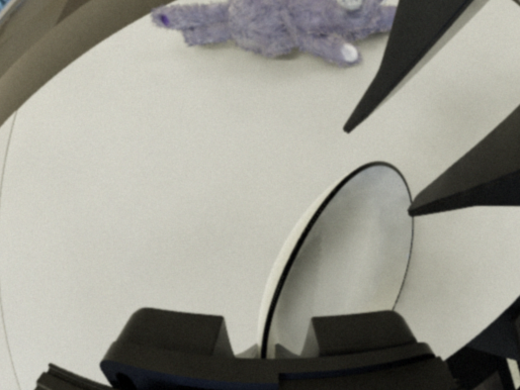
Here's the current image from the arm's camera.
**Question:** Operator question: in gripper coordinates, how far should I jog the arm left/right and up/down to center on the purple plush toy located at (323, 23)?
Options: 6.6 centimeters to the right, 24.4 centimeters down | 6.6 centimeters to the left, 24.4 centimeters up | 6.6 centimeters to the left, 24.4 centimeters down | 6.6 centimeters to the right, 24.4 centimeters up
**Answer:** 6.6 centimeters to the right, 24.4 centimeters up

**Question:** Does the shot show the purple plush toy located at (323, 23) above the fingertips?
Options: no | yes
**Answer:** yes

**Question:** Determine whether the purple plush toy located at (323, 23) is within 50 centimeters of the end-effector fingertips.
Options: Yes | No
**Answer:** Yes

